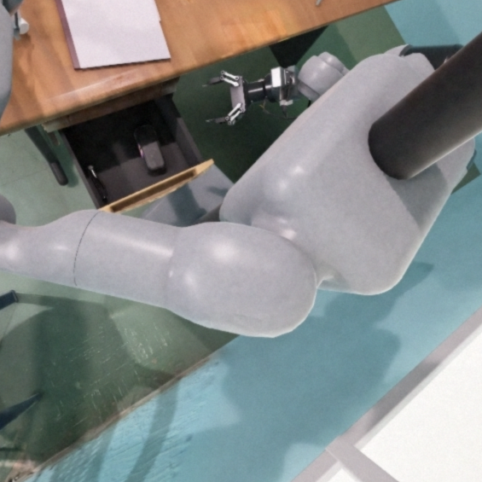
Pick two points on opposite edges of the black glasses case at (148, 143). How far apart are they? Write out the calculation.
Physical span ≈ 15.0 cm
Endpoints: (142, 126), (158, 171)
Apparent span = √((158 − 142)² + (171 − 126)²) = 48 px
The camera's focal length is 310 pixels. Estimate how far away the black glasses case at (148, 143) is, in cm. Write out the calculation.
Distance from the camera = focal length × physical span / apparent span = 310 × 15.0 / 48 = 96.9 cm
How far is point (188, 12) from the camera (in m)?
0.856
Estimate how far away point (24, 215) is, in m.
1.287
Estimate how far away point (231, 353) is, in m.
1.281
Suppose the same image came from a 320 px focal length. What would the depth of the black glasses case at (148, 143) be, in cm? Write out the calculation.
Distance from the camera = focal length × physical span / apparent span = 320 × 15.0 / 48 = 100.0 cm
